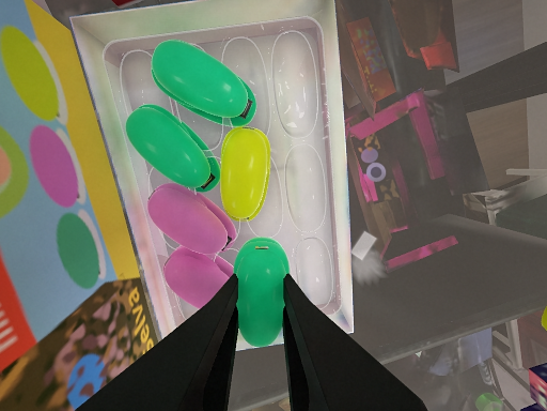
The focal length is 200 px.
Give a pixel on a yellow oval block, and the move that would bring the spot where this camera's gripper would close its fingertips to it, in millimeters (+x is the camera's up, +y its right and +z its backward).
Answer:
(244, 164), offset (63, -9, 3)

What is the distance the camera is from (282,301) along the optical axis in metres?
0.096

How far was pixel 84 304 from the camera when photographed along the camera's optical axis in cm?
8.2

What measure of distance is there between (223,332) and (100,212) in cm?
8.1

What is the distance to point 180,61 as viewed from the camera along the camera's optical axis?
0.098 metres

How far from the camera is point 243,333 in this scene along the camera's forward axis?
0.098 metres

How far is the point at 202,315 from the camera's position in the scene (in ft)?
0.216

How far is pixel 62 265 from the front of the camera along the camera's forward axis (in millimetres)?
76

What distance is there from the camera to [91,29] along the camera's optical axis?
0.331 ft

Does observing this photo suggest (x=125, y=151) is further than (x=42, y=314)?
Yes

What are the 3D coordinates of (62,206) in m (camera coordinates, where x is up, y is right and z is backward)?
(0.000, -0.083, -0.079)

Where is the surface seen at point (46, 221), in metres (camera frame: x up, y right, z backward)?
(-0.006, -0.083, -0.073)

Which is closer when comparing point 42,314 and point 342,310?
point 42,314

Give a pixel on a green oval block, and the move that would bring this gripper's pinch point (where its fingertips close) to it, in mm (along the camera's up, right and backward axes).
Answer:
(258,300), offset (-3, -1, 19)

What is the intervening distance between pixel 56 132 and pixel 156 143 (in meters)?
0.036

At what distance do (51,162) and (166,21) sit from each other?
87 millimetres

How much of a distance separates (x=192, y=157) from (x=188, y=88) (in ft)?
0.112

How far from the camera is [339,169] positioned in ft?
0.406

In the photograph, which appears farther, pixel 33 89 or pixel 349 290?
pixel 349 290

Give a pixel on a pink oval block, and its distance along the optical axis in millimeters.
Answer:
[180,204], 113 millimeters
